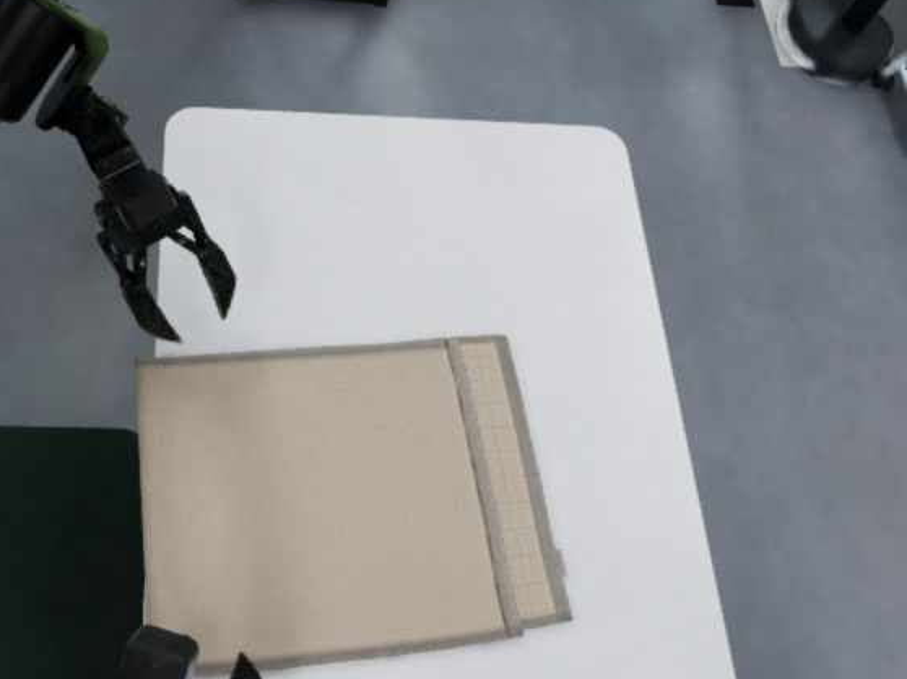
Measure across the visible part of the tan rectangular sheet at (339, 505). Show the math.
Actual size ≈ 42.4 cm
Endpoints: (143, 518), (542, 492)
Size in pixels = sqrt((542 - 143)^2 + (518 - 492)^2) = 400 px
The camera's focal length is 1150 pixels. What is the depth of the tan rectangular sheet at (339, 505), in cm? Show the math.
Distance from the camera = focal length * actual size / size in pixels = 1150 * 42.4 / 400 = 121.9 cm
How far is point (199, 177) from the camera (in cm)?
139.4
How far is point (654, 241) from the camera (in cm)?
245.1
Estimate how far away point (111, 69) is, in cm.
243.8
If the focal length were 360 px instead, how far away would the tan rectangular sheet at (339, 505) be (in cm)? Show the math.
Distance from the camera = focal length * actual size / size in pixels = 360 * 42.4 / 400 = 38.2 cm
